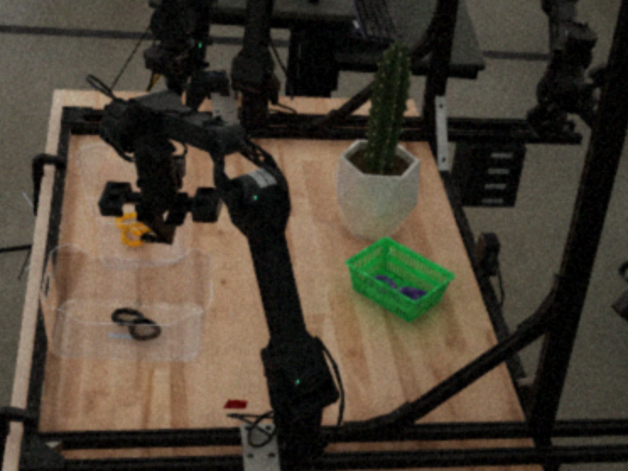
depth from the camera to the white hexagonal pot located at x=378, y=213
2.17 metres
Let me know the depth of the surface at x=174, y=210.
1.90 metres
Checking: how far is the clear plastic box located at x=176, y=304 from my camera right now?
2.04 metres
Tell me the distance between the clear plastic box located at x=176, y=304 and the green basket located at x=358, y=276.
0.31 metres
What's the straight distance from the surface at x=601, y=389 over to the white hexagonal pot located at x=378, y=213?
1.36 metres
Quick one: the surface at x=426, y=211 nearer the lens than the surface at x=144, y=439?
No
